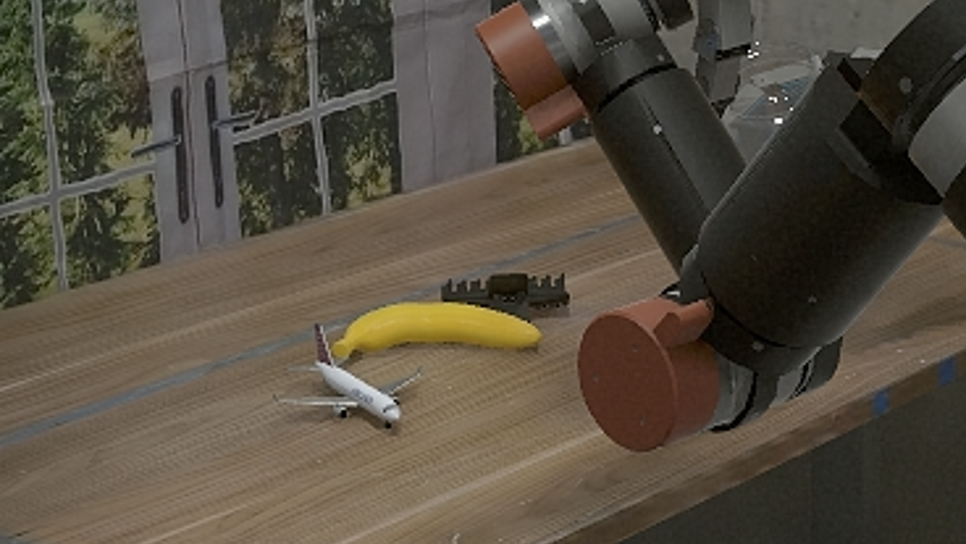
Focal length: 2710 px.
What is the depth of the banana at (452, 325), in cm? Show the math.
True span ≈ 14.9 cm
Edge pixels: (346, 331), (527, 322)
Apparent span = √((527 - 346)² + (331 - 322)²) = 181 px
Distance = focal length · true span / apparent span = 2710 · 14.9 / 181 = 223.1 cm
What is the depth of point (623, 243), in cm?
257.8
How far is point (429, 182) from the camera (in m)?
2.82
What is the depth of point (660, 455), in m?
2.01
